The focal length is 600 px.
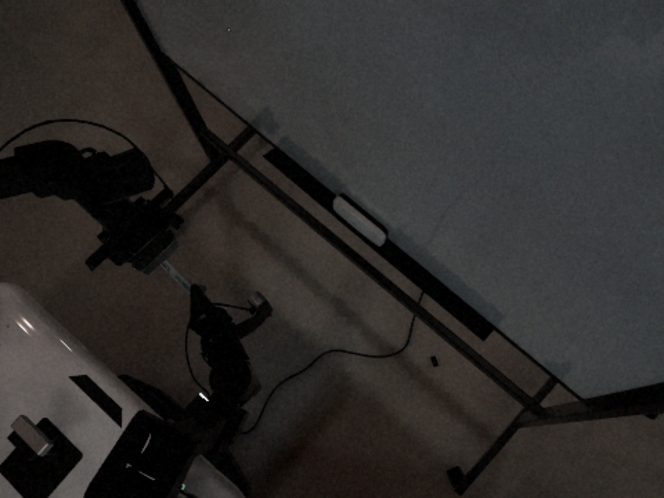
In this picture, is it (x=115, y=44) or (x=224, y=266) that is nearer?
(x=224, y=266)

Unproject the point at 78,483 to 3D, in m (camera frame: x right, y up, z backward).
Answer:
(-0.453, -0.419, -1.047)

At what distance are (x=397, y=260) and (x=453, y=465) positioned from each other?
2.593 feet

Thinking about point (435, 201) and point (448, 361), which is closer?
point (435, 201)

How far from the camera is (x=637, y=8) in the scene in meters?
0.40

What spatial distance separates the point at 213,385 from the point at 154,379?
1.07m

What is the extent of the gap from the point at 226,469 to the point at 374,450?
426mm

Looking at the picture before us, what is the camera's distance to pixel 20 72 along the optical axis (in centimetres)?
225.7

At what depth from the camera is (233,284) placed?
75.51 inches

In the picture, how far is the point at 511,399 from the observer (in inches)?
68.94

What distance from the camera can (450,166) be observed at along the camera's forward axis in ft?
2.53

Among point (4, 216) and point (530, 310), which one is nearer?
point (530, 310)

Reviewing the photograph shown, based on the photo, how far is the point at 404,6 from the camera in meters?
0.58

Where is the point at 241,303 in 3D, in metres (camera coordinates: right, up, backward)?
(-0.290, -0.175, -1.895)

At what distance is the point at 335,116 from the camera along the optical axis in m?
0.92

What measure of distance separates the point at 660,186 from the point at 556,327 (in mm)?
453

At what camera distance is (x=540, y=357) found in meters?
1.10

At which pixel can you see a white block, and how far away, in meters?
(376, 235), 1.177 meters
